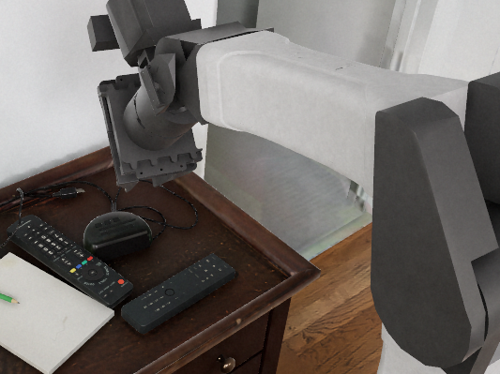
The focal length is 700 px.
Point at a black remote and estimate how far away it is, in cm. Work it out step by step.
Position in the image: (84, 269)
Endpoints: (61, 276), (82, 247)
Span in the image = √((82 − 61)² + (276 − 247)²) = 36 px
Actual span ≈ 5.2 cm
Depth = focal length × actual span / span in the image = 700 × 5.2 / 36 = 101.1 cm
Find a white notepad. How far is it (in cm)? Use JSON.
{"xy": [61, 328], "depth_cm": 89.5}
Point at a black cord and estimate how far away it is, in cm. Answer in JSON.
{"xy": [31, 196], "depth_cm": 108.4}
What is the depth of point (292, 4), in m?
2.392
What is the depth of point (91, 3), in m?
1.068
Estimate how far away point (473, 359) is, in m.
0.327
